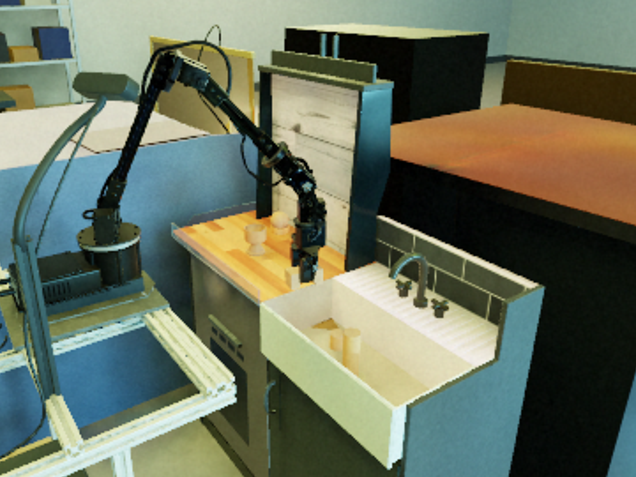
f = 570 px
How much more distant from the viewpoint is point [234, 412] than the tall wooden post at pixel [352, 363]? No need to be exact. Answer in a sentence. The depth gap between the tall wooden post at pixel [352, 363] and the farther point [234, 412] is 34 cm.
How much more distant from the viewpoint is point [497, 110] than point [458, 304]? No need to be exact. Answer in a sentence. The depth gap between point [458, 304] and the farther point [497, 110] is 72 cm.
How much more distant from the viewpoint is point [336, 246] than point [209, 357]? No need to be exact. Answer in a sentence. The depth gap between point [209, 357] and the farther point [336, 246] is 45 cm.
How much more distant from the viewpoint is point [573, 128] than point [257, 472]? No need to be exact. Answer in a sentence. The depth gap between point [257, 472] and the farther point [573, 128] is 28 cm.
